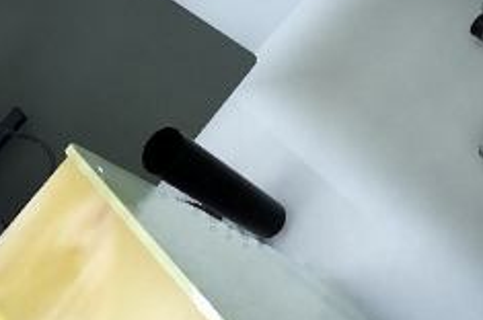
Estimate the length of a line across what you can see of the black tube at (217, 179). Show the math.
Real size ≈ 11.3 cm
Endpoints: (201, 204), (228, 164)
Size in pixels = √((228 − 201)² + (204 − 164)²) = 48 px
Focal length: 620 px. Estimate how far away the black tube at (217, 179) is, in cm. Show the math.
Depth = focal length × real size ÷ size in pixels = 620 × 11.3 ÷ 48 = 146.0 cm
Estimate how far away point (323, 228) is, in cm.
163.5
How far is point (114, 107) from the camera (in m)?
2.101
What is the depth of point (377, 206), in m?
1.595
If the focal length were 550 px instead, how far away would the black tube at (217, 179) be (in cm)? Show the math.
Depth = focal length × real size ÷ size in pixels = 550 × 11.3 ÷ 48 = 129.5 cm
